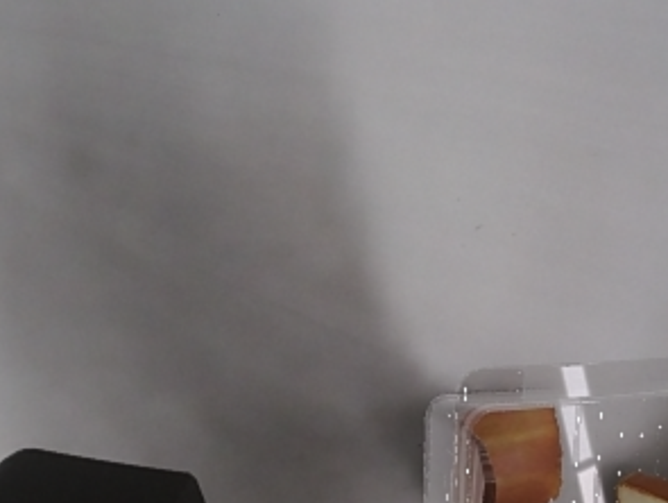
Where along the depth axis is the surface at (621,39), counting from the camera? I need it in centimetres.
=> 26
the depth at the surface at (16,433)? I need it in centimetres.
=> 21
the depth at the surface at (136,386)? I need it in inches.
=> 9
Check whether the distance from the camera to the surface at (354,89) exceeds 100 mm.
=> yes
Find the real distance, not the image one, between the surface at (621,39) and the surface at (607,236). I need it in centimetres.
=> 9
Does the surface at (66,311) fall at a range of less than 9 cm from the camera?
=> no
